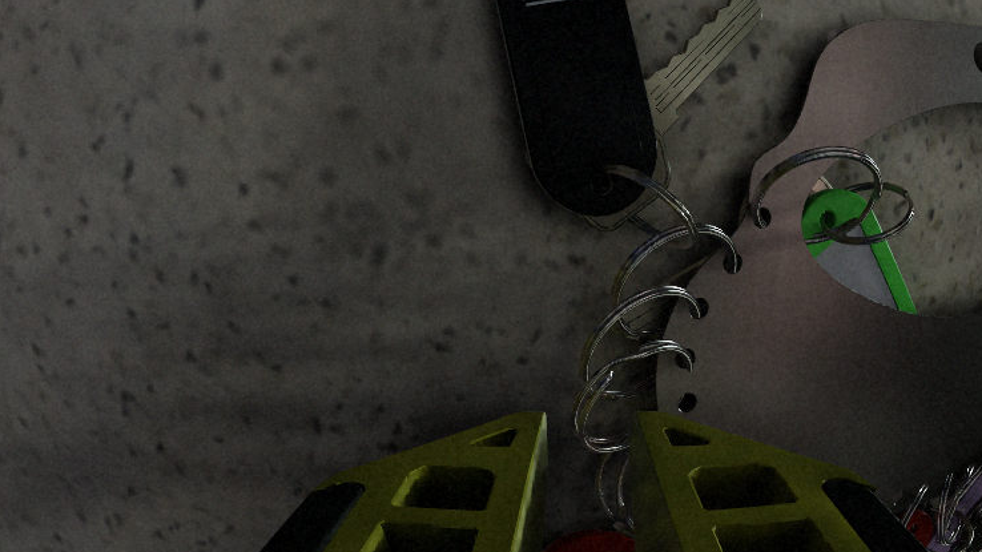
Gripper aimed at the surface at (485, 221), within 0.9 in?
no
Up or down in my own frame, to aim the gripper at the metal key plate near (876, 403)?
down
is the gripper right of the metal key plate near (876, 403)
no
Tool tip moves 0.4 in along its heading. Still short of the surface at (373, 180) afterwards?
yes
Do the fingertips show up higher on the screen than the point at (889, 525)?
yes
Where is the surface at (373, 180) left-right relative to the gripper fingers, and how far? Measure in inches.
1.4 in to the left
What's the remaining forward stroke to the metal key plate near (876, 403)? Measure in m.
0.016 m
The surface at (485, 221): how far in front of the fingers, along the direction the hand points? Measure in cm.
2.2 cm
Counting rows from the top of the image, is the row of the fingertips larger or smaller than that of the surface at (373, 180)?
larger
